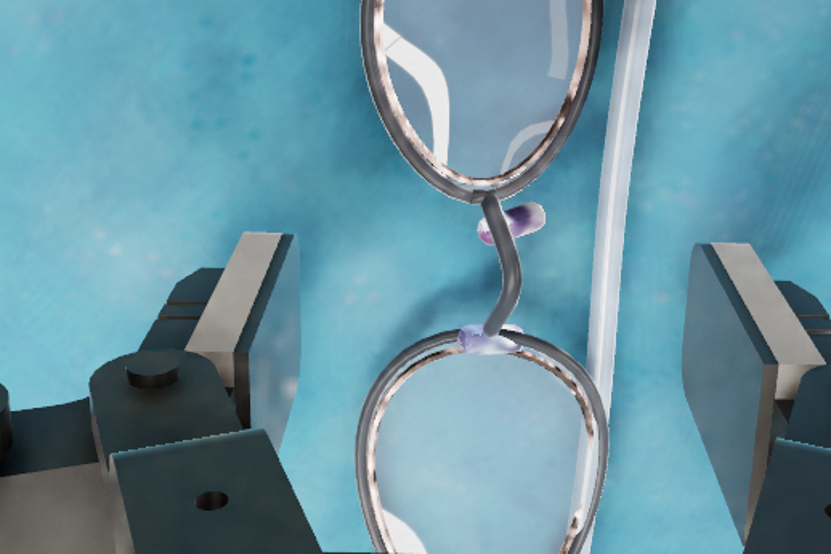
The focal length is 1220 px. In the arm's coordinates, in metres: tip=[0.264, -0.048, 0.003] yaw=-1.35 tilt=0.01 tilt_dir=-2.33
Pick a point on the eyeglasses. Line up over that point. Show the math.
Eyeglasses: pixel (440, 456)
Spot straight below the gripper: (491, 267)
Error right in the picture ≈ -0.006 m
Error up in the picture ≈ -0.028 m
Picture right, in the arm's axes = (cos(yaw), sin(yaw)) = (cos(-1.35), sin(-1.35)) = (0.219, -0.976)
Picture up, in the arm's axes = (-sin(yaw), cos(yaw)) = (0.976, 0.219)
Move = error right · picture right + error up · picture up = -0.006 · (0.219, -0.976) + (-0.028) · (0.976, 0.219) = (-0.029, 0.000) m
Goal = tip + move = (0.264, -0.048) + (-0.029, 0.000) = (0.235, -0.048) m
Distance to move = √((-0.029)² + 0.000²) = 0.029 m
Lined up before the move (within 0.02 m)? 0.029 ≥ 0.02, so no
